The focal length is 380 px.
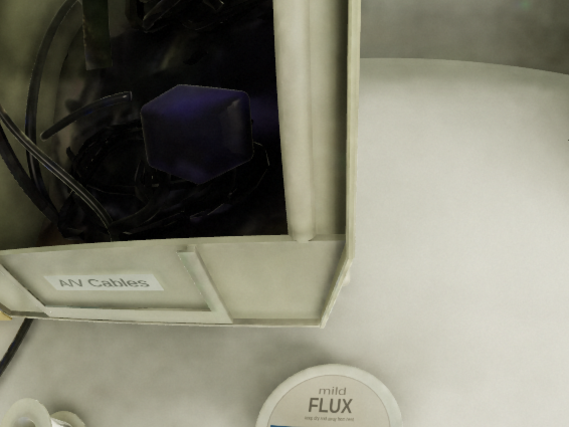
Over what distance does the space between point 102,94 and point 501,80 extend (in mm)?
343

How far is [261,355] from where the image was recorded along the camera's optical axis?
17.9 cm

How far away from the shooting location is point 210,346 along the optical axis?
18.6 cm

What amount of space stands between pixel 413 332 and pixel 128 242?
0.138 m

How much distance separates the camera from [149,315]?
0.505ft

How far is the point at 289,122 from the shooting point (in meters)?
0.094

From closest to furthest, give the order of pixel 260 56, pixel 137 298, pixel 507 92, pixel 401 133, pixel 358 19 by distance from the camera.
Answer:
pixel 358 19 → pixel 137 298 → pixel 260 56 → pixel 401 133 → pixel 507 92

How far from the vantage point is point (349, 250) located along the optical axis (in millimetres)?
104

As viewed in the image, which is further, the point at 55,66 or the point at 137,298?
the point at 55,66

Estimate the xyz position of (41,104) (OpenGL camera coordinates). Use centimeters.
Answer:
(-15.5, 7.4, -20.3)

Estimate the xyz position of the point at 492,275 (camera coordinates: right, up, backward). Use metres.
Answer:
(0.115, -0.032, -0.186)

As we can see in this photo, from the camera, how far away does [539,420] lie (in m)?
0.129

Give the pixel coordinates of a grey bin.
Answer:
[217,279]

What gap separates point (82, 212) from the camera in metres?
0.201

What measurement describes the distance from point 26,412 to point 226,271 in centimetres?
13.6

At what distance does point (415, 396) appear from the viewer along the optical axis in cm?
15.2

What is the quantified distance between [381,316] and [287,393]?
70 mm

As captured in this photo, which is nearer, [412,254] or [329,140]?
[329,140]
